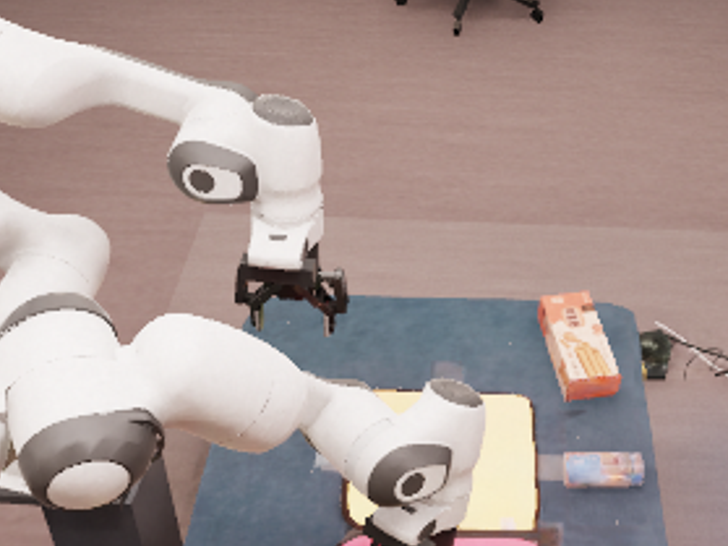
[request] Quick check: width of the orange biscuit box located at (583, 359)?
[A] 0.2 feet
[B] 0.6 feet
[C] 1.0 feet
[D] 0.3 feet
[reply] D
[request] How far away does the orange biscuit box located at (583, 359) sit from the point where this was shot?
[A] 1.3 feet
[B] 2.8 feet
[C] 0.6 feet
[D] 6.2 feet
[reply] D
